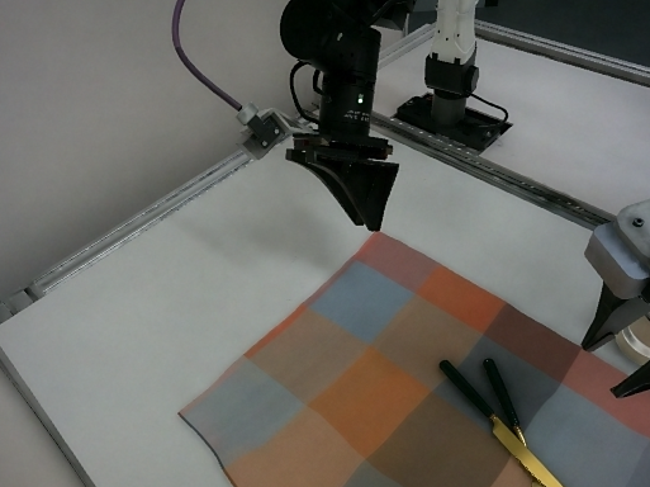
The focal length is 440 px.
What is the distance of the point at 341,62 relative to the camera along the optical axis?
0.415 meters

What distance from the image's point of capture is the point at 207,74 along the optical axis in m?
0.784

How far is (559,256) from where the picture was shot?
62.7 cm

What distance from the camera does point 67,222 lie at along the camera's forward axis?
0.726 meters

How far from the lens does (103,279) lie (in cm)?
66.5

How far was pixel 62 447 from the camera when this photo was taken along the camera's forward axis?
20.17 inches

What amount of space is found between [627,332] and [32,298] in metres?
0.825

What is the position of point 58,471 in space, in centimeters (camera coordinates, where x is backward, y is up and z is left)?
(-44.7, -23.2, 26.9)

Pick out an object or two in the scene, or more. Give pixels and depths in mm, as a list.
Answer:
- fork (501, 391): 486 mm
- knife (525, 458): 437 mm

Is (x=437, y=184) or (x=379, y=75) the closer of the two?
(x=437, y=184)

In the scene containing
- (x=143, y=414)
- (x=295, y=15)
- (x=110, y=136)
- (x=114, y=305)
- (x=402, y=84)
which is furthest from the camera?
(x=402, y=84)

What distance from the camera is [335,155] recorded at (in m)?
0.440

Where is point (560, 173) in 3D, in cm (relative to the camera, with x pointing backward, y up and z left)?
(-74.1, 12.2, -41.0)

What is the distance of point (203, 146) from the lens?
847 millimetres

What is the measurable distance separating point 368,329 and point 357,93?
0.954 ft

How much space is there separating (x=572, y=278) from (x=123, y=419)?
0.614m

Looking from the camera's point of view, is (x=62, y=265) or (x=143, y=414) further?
(x=62, y=265)

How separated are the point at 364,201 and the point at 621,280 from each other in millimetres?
286
